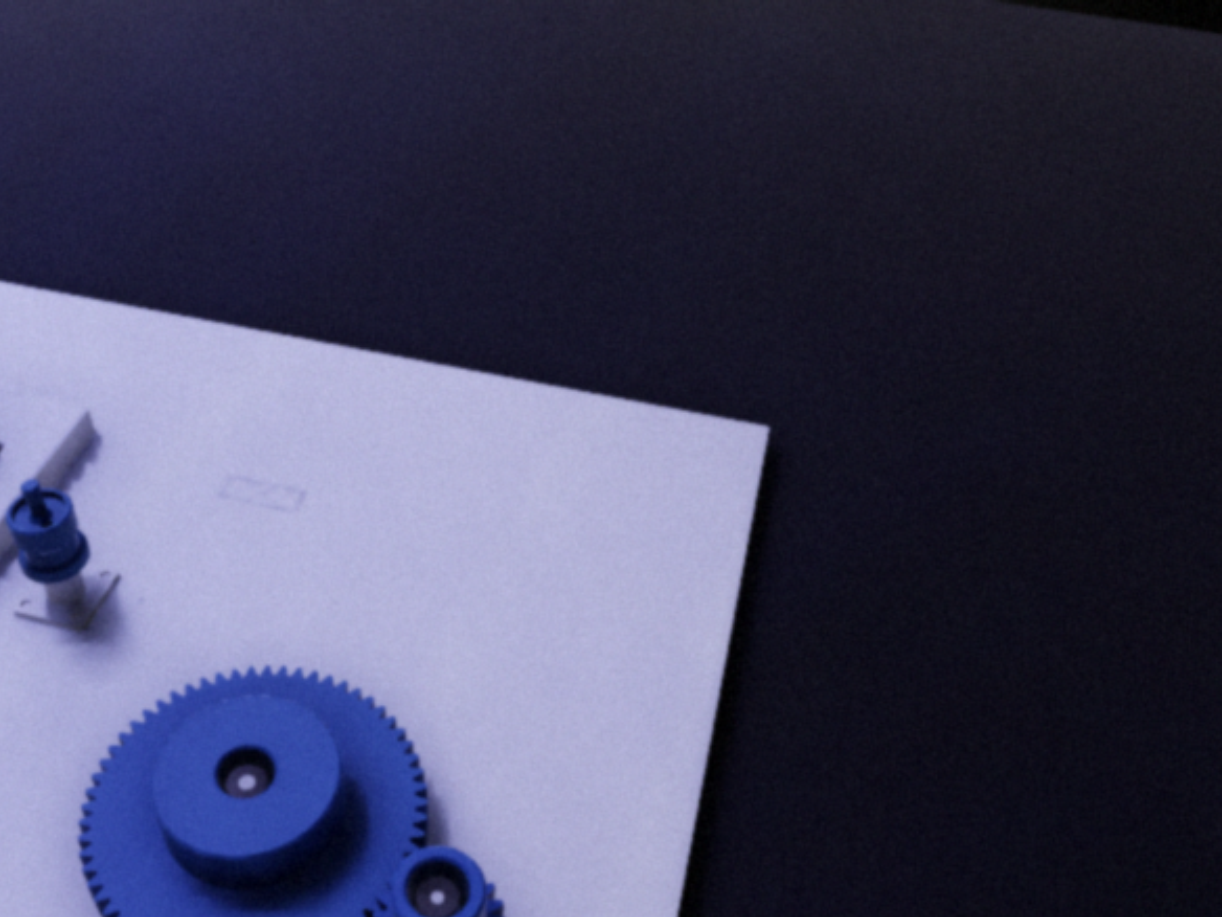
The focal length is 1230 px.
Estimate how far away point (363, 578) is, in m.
0.272
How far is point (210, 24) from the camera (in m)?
0.492
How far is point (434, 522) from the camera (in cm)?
28.4
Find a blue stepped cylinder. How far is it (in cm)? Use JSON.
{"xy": [55, 532], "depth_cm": 24.8}
